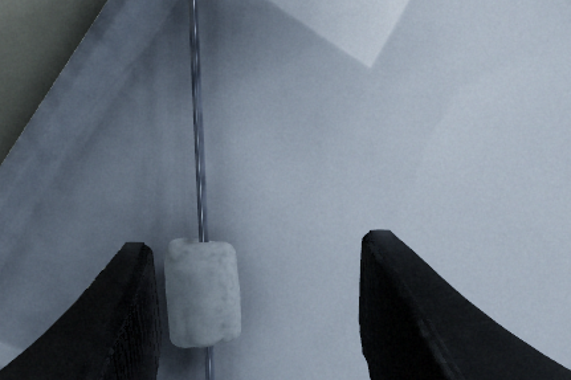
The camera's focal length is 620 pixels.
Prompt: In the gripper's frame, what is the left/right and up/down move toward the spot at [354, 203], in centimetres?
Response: right by 3.2 cm; down by 1.9 cm

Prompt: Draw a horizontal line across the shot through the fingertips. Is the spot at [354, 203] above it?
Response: yes

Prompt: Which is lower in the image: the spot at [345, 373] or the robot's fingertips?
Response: the spot at [345, 373]

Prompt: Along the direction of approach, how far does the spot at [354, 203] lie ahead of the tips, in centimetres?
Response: 6.3 cm

